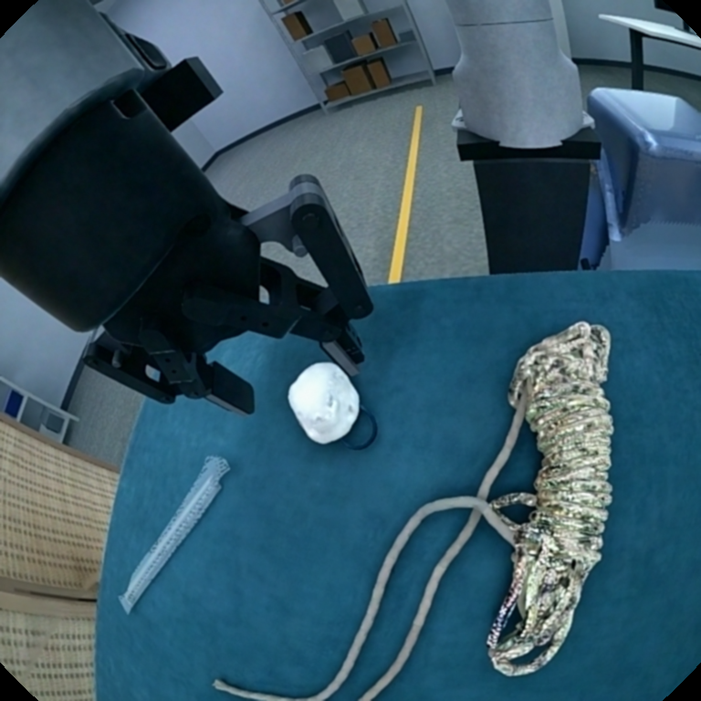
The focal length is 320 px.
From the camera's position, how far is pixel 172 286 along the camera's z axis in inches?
4.06

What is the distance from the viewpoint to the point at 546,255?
1.267 feet

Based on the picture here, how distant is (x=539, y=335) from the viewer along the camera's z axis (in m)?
0.19

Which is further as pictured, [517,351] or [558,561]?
[517,351]

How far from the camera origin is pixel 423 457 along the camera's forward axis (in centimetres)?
18.5

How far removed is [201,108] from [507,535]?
242 millimetres

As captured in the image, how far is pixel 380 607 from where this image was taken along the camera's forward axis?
0.15m

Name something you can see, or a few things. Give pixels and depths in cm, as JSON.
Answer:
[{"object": "plastic wrapped tube", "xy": [189, 506], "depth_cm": 22.1}]

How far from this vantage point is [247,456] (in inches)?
9.28

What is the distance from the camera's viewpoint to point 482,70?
22.3cm

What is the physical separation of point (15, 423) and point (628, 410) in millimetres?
1077

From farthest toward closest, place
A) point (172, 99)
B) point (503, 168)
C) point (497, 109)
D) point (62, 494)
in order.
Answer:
point (62, 494) > point (503, 168) > point (497, 109) > point (172, 99)

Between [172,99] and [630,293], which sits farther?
[630,293]

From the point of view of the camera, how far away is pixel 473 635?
11.9 centimetres

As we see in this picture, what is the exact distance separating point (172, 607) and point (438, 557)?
0.23m

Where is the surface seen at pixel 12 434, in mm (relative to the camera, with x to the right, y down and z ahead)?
(-812, 203, 450)

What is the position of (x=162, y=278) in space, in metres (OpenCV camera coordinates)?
(-0.066, -0.025, 0.099)

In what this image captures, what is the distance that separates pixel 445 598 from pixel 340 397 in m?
0.14
